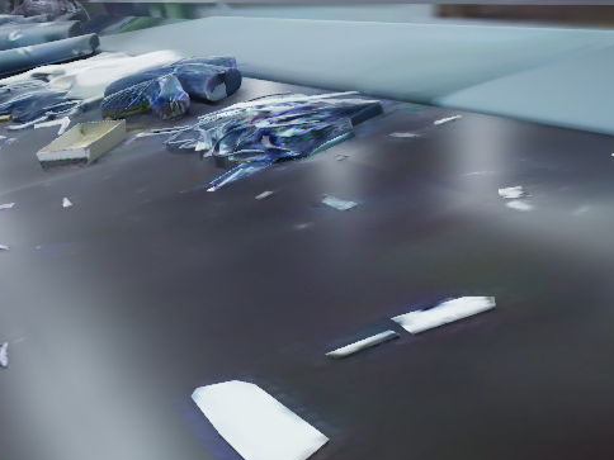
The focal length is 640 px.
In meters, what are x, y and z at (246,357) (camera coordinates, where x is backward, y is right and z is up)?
(-0.559, -0.053, -0.112)

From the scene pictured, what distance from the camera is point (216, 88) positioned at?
4.946 feet

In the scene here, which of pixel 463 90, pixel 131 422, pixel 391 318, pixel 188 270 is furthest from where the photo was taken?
pixel 463 90

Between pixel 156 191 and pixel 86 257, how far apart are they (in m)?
0.221

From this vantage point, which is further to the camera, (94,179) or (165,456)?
(94,179)

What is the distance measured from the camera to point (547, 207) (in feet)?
2.558

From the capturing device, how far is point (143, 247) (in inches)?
31.43

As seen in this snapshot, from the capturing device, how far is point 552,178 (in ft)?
2.830

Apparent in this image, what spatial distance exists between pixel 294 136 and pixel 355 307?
0.546 meters

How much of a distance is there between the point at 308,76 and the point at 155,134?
1.564 feet

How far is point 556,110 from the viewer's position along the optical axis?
43.13 inches

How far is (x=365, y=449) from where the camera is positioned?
1.458 feet

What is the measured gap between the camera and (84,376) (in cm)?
55.8

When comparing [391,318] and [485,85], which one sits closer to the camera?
[391,318]

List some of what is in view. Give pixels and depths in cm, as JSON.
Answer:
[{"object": "paper snippet", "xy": [449, 311], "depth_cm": 59.0}, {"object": "oblong paper scrap", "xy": [250, 426], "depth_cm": 47.5}]

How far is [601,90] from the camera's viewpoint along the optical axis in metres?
1.182

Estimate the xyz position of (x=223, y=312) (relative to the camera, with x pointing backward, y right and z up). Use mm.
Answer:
(-634, -82, -82)

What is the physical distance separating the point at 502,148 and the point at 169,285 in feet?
1.864
